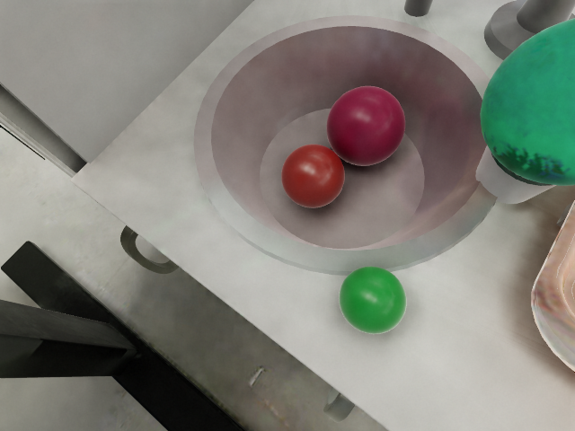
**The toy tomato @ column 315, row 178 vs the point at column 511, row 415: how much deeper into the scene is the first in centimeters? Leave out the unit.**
6.6

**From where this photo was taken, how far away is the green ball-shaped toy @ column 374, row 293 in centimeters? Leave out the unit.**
13.4

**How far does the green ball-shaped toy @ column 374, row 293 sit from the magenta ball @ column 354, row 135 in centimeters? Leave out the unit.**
10.5

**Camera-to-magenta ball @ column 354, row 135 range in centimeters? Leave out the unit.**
20.5

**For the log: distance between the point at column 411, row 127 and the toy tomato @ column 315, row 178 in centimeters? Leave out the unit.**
9.2

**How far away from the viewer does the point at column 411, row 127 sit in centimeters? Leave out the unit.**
24.2

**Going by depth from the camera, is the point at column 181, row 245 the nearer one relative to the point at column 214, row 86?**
yes

